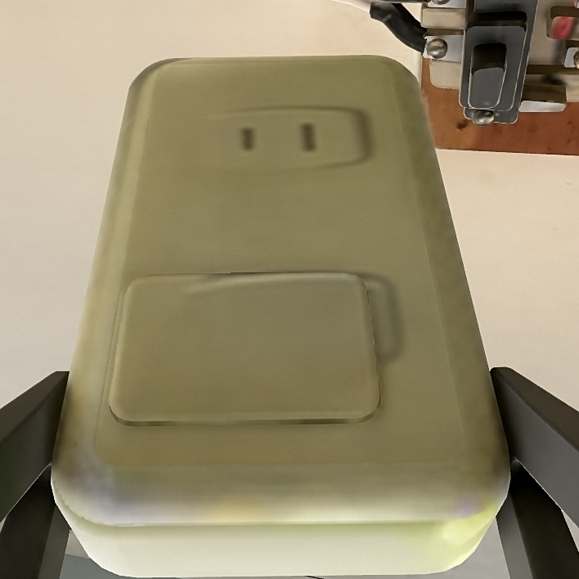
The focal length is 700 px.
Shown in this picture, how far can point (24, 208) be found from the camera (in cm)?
36.9

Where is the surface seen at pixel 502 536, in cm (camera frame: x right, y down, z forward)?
(3.2, 3.7, 10.9)

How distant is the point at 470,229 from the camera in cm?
31.8

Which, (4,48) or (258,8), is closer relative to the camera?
(258,8)

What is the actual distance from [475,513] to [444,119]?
7.06 inches

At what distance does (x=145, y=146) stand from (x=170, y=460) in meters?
0.07

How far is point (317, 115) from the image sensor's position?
142 millimetres

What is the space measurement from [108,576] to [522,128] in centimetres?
102.0

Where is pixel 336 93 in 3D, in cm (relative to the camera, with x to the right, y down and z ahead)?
(1.0, -4.1, 14.7)

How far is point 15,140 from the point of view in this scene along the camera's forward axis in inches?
12.82

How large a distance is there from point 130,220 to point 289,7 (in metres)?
0.15

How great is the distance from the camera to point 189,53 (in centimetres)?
26.6

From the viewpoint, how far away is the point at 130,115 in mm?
144

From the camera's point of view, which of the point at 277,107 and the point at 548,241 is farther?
the point at 548,241

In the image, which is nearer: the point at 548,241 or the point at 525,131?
the point at 525,131

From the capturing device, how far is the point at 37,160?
33.5 cm

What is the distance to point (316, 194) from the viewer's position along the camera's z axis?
0.13 metres
